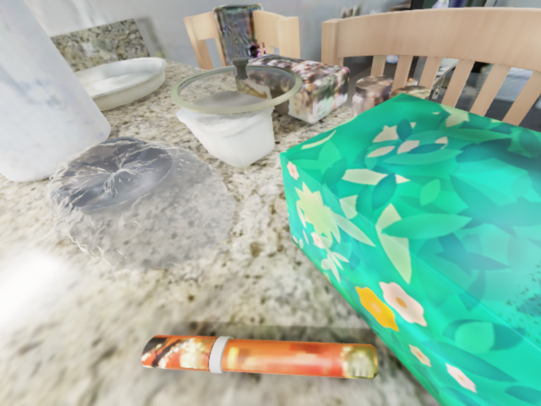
**Question:** Which of the surface at (536, 188) and the wooden chair near (516, 35) is the camera farther from?
A. the surface at (536, 188)
B. the wooden chair near (516, 35)
**Answer:** B. the wooden chair near (516, 35)

**Question:** distance camera the orange pen near (226, 349)
A. 0.088 m
B. 0.133 m
**Answer:** B. 0.133 m

**Question:** When you look at this picture and think about how far things are from the camera, which would you say is nearer, the white dish near (148, 77) or the glass pot lid near (230, 92)?
A. the white dish
B. the glass pot lid
**Answer:** B. the glass pot lid

**Question:** Which would the camera see as farther away: the surface at (22, 102) or the surface at (365, 372)?
A. the surface at (365, 372)
B. the surface at (22, 102)
**Answer:** B. the surface at (22, 102)

